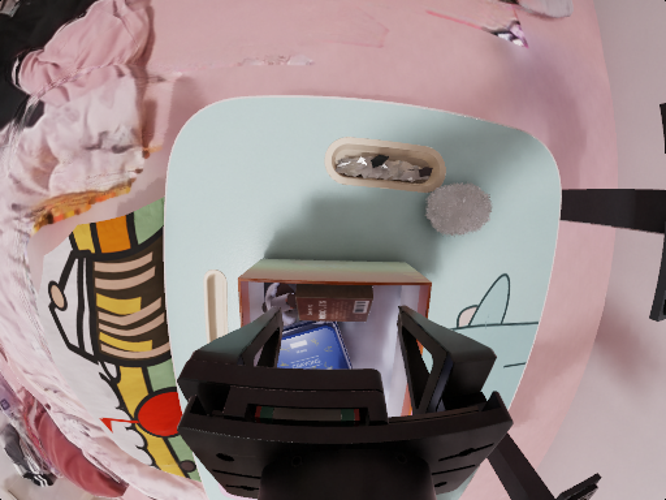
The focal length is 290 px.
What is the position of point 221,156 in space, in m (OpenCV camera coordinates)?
(-0.097, -0.081, 0.228)

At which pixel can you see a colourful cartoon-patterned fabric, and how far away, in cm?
[95,274], 20.3 cm

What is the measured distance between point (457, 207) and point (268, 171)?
155 millimetres

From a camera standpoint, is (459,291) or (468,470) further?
(459,291)

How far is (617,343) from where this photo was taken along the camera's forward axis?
43.0 cm

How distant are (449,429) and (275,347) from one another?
0.106 meters

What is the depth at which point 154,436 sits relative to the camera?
25.1 cm

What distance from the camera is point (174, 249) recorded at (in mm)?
240

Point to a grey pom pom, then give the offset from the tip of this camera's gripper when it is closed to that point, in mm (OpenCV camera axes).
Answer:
(455,205), offset (88, -72, 34)

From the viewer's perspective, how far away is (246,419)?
0.226ft

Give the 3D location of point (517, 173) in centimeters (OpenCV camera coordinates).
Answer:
(18.0, -7.4, 23.3)

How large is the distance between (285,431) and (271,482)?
0.059 feet

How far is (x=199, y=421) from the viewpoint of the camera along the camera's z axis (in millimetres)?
65

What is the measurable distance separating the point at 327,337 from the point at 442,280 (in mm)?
116

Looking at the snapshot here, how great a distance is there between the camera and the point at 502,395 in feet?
0.892

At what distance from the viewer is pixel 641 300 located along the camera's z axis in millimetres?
372

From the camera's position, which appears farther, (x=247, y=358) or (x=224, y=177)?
(x=224, y=177)

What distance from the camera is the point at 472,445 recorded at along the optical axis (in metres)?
0.067

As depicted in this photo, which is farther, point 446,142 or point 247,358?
point 446,142
